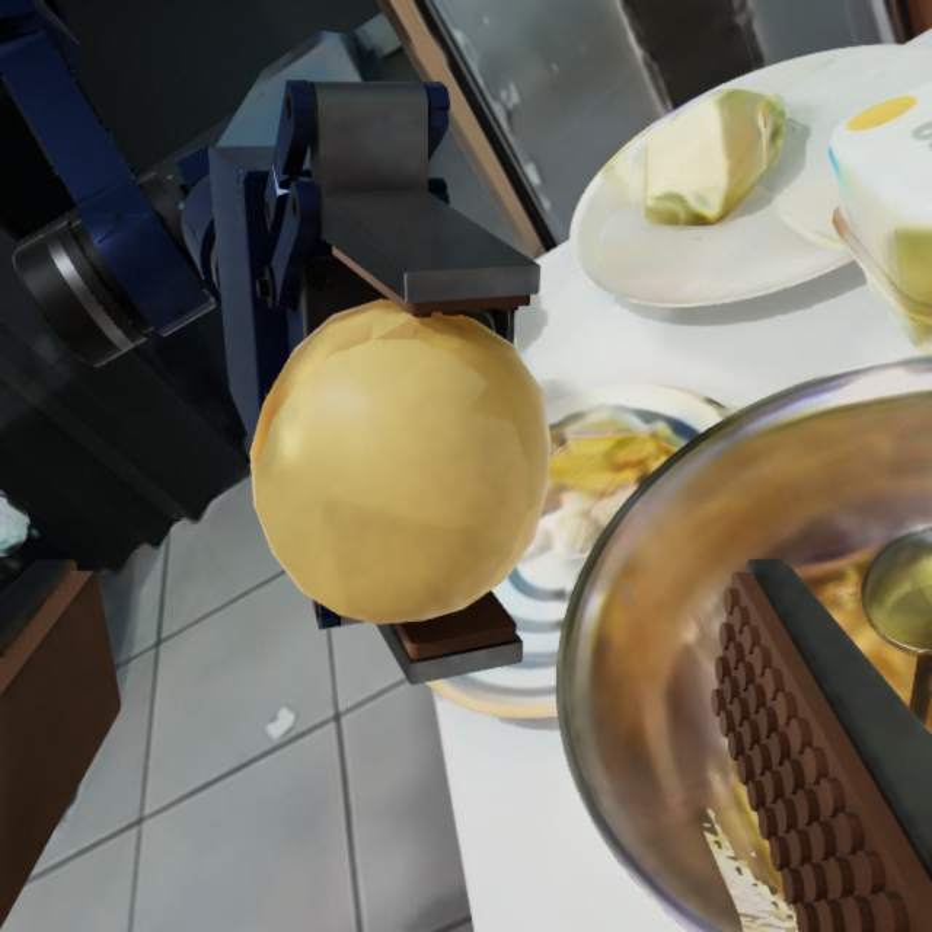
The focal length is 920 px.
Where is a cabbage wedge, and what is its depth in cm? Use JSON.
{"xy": [740, 125], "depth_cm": 54.4}
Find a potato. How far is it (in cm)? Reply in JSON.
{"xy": [398, 414], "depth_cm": 13.2}
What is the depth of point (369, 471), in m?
0.134
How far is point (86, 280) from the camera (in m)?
0.402
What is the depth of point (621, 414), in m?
0.500
